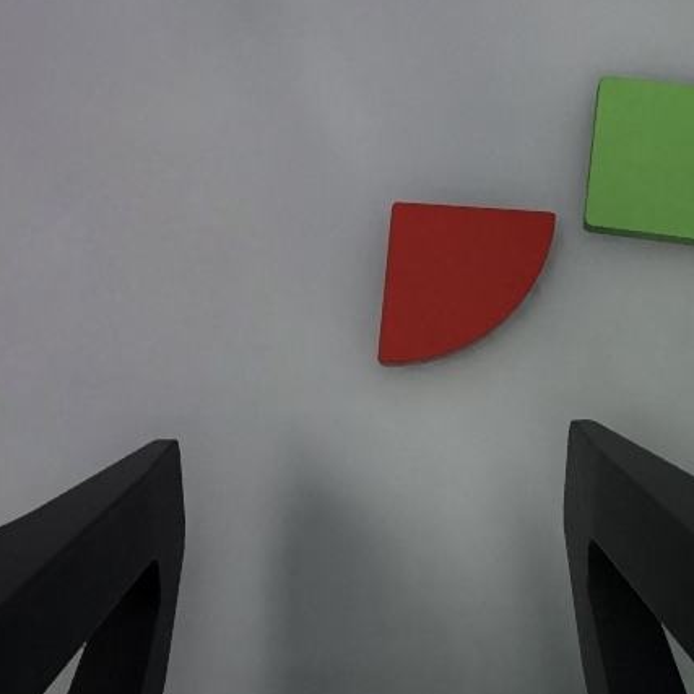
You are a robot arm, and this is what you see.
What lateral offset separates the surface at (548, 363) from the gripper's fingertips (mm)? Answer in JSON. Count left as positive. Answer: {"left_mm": -26}
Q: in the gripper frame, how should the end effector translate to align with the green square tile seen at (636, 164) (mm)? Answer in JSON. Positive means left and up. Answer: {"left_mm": -40, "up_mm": 21}
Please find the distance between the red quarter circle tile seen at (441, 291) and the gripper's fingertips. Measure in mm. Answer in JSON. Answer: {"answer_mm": 41}
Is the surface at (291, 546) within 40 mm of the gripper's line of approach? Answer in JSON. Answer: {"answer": true}
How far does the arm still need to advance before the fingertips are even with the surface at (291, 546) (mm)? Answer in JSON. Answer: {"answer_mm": 22}
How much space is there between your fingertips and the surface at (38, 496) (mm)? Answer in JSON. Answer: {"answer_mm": 62}
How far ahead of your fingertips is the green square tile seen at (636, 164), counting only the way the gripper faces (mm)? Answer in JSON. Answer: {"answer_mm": 51}
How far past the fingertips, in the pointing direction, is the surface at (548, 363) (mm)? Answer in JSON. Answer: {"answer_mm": 36}
